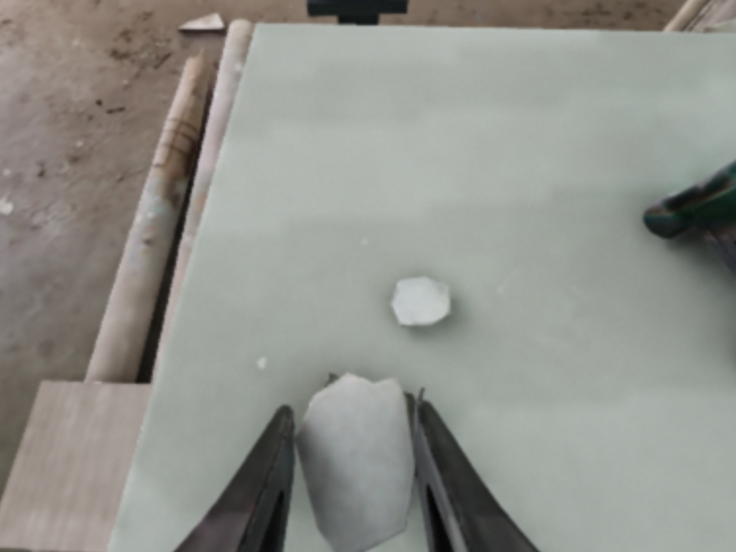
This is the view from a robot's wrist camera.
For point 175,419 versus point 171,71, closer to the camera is point 175,419.
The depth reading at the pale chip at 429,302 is 13.7cm.
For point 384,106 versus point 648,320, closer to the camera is point 648,320.
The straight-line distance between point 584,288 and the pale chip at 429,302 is 6.7cm.
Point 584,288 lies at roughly 14.7cm from the camera.
